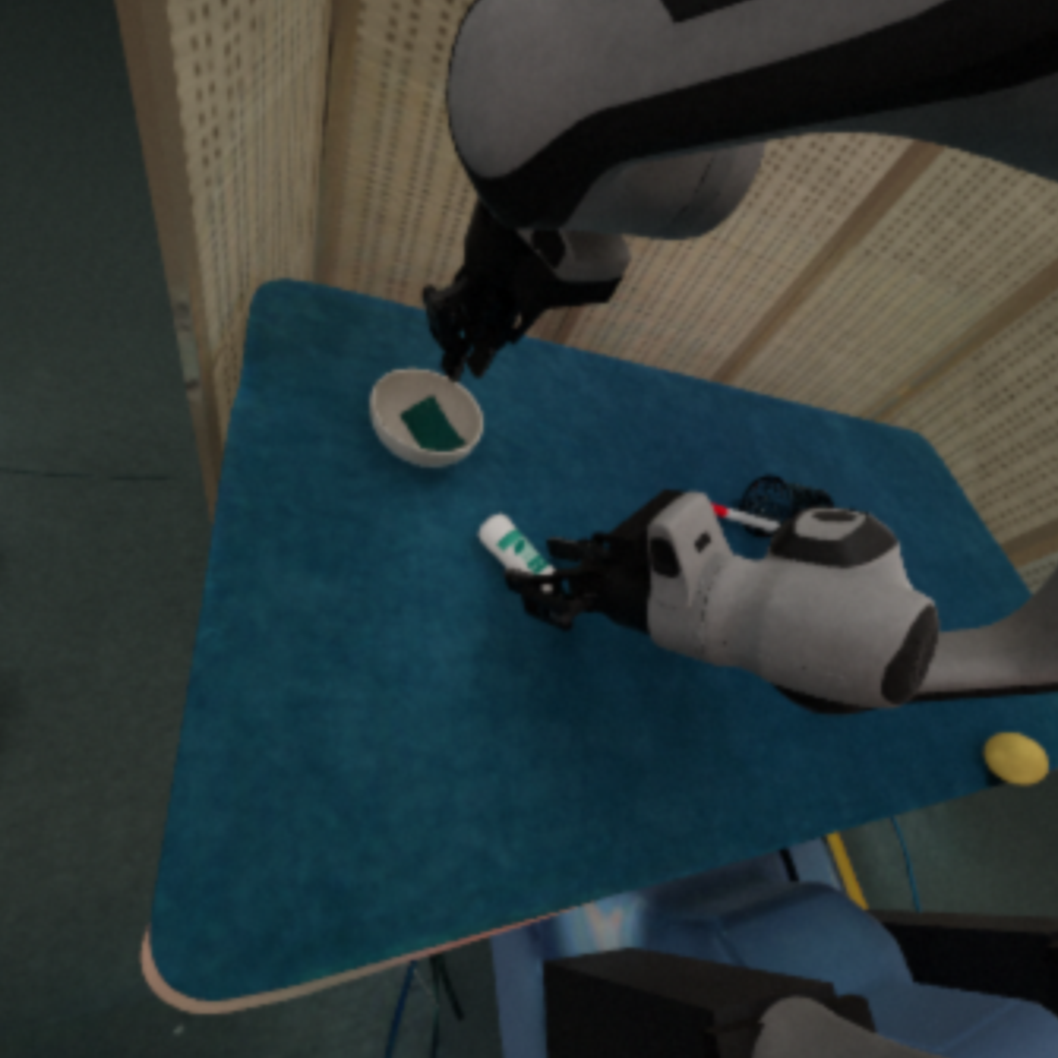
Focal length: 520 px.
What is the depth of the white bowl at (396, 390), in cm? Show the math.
True span ≈ 11.9 cm
Edges: (372, 418), (483, 418)
Span in the image = 483 − 372 = 111 px
Depth = focal length × true span / span in the image = 520 × 11.9 / 111 = 55.7 cm
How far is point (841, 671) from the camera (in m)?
0.325
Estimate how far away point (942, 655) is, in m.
0.432
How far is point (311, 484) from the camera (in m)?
0.519
